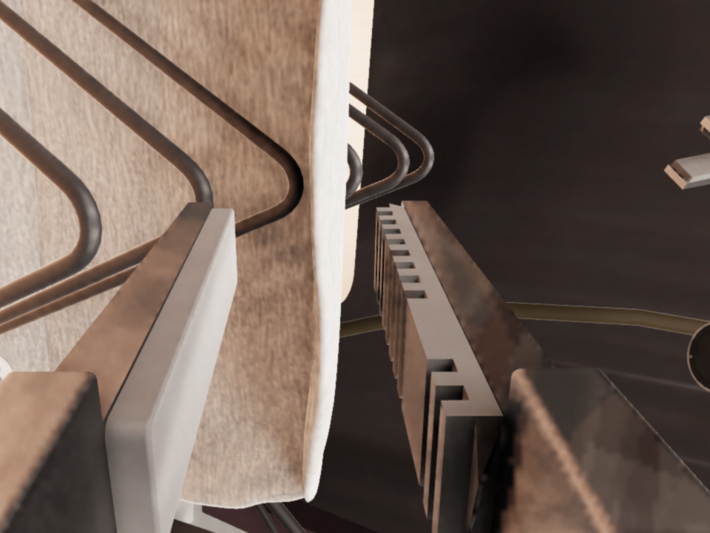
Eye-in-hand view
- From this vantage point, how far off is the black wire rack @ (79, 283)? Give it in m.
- about 0.147 meters
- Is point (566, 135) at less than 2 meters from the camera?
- yes
